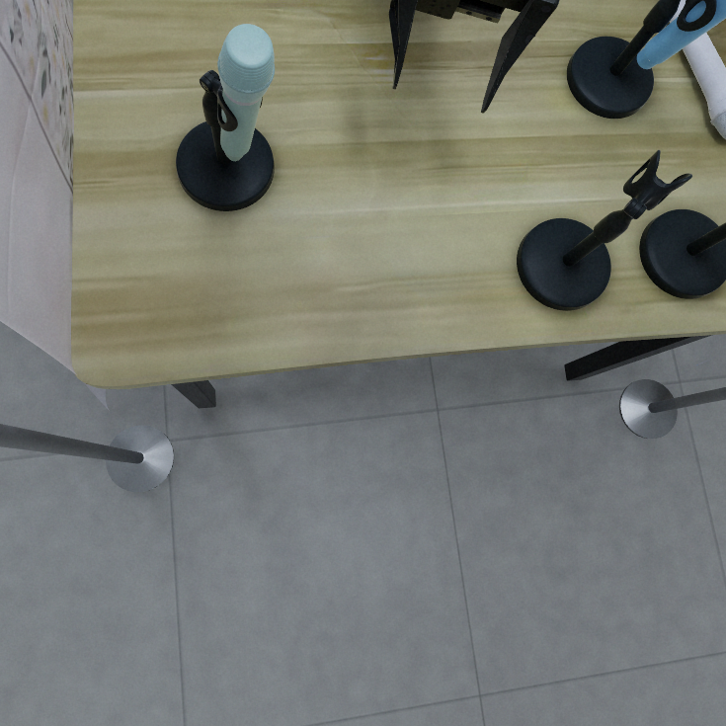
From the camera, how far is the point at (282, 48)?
812 millimeters.
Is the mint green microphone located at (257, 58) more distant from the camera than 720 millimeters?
No.
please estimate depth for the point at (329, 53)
818 millimeters.
